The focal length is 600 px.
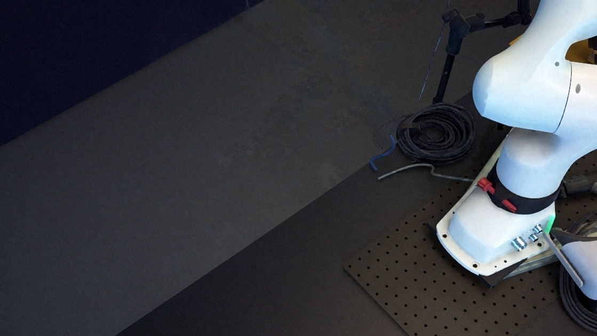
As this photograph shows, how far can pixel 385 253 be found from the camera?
3.931 feet

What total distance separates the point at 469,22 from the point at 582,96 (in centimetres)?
44.2

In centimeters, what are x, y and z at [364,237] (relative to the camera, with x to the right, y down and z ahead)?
(13.5, 14.2, 123.8)

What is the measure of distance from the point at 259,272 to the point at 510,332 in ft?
1.59

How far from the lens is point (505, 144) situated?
1022mm

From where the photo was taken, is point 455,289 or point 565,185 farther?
point 565,185

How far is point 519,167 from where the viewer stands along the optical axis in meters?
0.99

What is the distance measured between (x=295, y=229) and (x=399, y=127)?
0.34 meters

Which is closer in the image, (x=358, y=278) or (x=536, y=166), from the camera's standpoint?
(x=536, y=166)

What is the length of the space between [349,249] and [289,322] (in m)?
0.20

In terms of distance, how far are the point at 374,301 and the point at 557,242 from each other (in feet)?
1.22

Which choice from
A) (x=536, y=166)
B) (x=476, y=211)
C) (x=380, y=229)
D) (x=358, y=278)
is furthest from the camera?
(x=380, y=229)

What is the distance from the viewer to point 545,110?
0.88 meters

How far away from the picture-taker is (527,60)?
0.87m

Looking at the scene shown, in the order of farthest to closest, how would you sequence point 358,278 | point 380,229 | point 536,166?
point 380,229 > point 358,278 > point 536,166

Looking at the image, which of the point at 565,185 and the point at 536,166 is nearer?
the point at 536,166

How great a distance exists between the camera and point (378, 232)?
124.3cm

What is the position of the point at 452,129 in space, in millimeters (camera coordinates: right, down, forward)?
(350, -88, 1375)

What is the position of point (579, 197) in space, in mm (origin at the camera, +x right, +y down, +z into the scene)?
(583, 62, 1251)

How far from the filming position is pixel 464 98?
4.751ft

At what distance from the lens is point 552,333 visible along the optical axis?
109.6 centimetres

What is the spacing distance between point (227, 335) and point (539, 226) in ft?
1.99

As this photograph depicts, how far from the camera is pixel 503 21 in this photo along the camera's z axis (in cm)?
131.2
